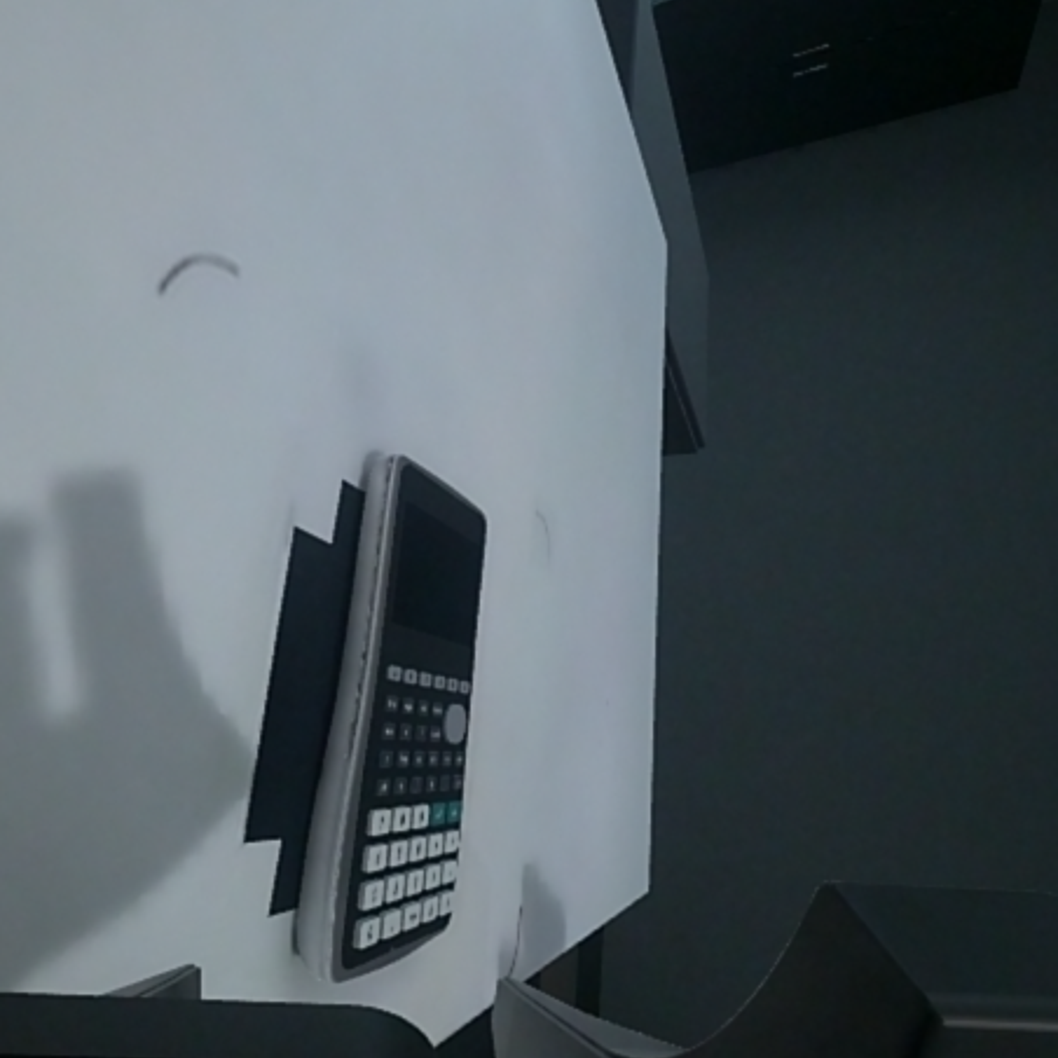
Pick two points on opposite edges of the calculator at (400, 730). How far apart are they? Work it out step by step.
Real span ≈ 18.4 cm
Edges: (366, 973), (437, 475)
Apparent span = √((437 − 366)² + (973 − 475)²) = 503 px
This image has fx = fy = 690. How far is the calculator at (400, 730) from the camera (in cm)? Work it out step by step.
Distance = focal length × real span ÷ apparent span = 690 × 18.4 ÷ 503 = 25.2 cm
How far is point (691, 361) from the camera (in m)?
1.495
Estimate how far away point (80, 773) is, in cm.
16.8
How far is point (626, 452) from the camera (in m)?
0.678
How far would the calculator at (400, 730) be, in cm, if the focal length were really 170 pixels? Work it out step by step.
Distance = focal length × real span ÷ apparent span = 170 × 18.4 ÷ 503 = 6.2 cm
